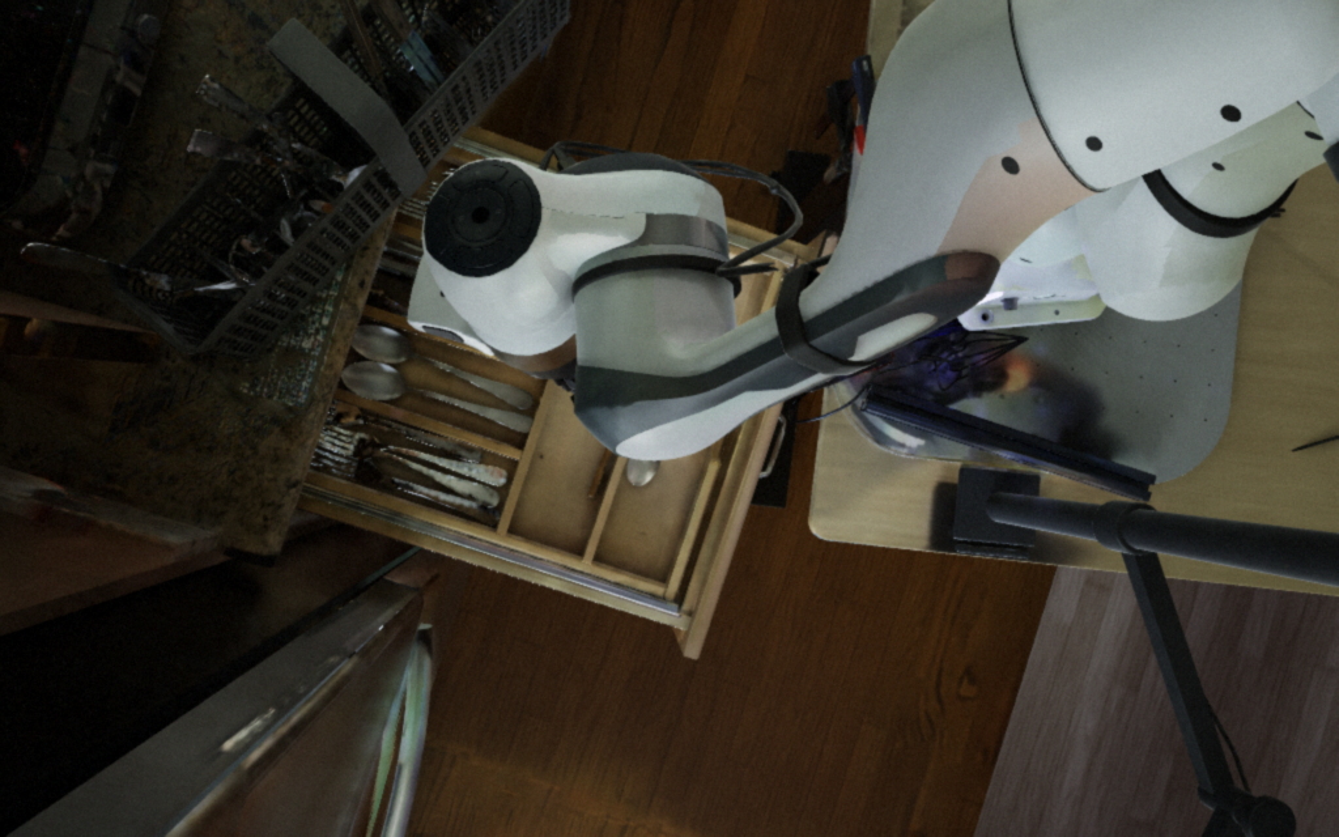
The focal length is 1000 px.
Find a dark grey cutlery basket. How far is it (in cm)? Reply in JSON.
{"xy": [311, 81], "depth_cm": 75.7}
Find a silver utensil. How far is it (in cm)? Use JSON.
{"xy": [213, 145], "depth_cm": 80.5}
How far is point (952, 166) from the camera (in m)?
0.428
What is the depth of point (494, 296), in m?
0.556
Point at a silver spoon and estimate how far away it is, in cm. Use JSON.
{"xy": [385, 378], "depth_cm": 108.2}
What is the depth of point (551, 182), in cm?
55.1
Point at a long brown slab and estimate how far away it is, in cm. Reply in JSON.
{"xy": [17, 313], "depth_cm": 73.1}
